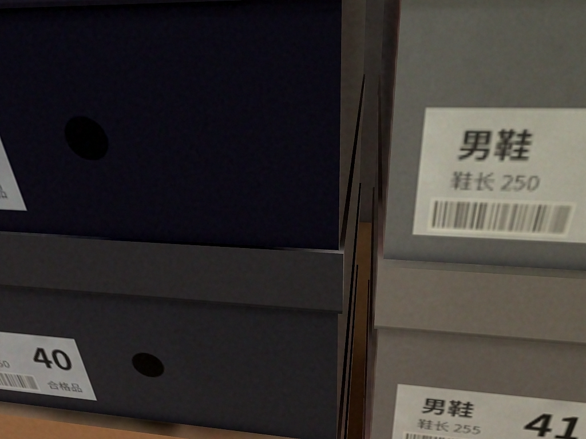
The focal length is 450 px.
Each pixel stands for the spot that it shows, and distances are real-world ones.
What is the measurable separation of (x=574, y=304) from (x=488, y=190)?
54mm

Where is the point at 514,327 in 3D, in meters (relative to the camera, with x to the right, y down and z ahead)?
(0.082, 0.040, 0.168)

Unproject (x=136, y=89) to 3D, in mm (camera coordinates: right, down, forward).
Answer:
(-54, -45, 157)

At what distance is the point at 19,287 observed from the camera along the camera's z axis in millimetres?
212

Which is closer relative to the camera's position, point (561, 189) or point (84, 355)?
point (561, 189)

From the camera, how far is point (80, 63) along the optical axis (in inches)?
6.13

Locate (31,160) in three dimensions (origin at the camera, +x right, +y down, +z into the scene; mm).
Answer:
(-104, -23, 179)

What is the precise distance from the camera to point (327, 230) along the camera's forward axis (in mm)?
172

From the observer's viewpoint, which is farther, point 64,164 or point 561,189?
point 64,164

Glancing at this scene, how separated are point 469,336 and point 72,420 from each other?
21.7 centimetres

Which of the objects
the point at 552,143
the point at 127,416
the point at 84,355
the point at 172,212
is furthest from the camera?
the point at 127,416

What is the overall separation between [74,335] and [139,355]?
0.034 meters

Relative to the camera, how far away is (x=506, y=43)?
5.00 inches

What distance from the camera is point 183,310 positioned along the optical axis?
205 mm

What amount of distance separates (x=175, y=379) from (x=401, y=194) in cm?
15.2

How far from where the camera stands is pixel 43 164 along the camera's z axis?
0.179m

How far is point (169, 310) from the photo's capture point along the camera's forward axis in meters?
0.206

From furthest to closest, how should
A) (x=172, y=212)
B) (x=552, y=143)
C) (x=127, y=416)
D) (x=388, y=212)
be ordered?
(x=127, y=416)
(x=172, y=212)
(x=388, y=212)
(x=552, y=143)

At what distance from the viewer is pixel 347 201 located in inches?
8.34

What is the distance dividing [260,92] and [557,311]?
130mm

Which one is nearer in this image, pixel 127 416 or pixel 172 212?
pixel 172 212

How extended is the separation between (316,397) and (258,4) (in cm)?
17.4

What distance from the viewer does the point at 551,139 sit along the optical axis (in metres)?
0.138
